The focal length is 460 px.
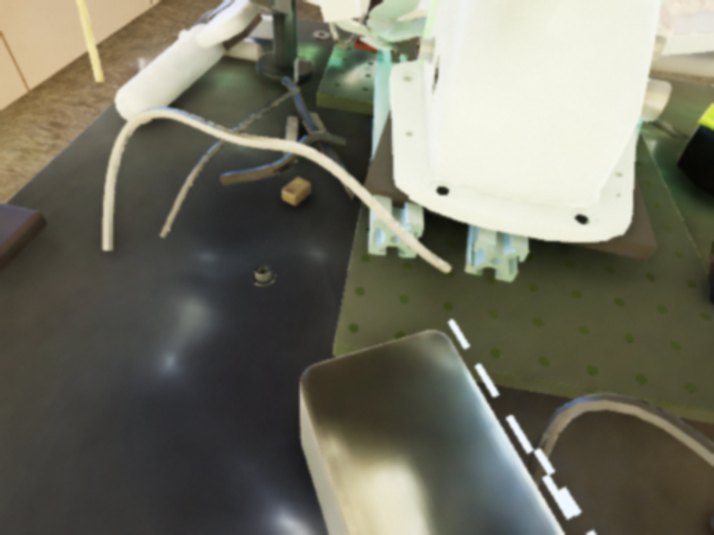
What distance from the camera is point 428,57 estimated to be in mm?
319

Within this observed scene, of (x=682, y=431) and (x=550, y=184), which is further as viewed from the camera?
(x=550, y=184)

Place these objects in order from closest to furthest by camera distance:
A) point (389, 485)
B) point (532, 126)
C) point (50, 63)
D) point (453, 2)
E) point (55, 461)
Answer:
point (389, 485) → point (55, 461) → point (532, 126) → point (453, 2) → point (50, 63)

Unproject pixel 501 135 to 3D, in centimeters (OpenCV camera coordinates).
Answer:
(7.7, -7.0, 24.4)

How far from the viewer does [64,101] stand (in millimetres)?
1680

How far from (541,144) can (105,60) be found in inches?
84.82

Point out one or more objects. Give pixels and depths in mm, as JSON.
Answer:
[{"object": "white elongated block", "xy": [191, 48], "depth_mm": 397}, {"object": "small tan block", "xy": [296, 194], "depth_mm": 317}]

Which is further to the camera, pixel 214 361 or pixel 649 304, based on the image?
pixel 649 304

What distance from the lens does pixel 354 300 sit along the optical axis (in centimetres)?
25.9

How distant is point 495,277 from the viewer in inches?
10.95

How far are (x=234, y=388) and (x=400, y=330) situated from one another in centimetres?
9.1

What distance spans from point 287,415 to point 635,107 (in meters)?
0.236

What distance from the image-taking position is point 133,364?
0.237 metres

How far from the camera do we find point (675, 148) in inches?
16.46

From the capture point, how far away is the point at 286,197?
32.1 centimetres

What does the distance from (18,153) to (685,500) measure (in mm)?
1819

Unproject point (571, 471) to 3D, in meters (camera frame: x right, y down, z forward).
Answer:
(0.102, 0.097, 0.219)

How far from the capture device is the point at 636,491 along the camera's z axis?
0.216 metres
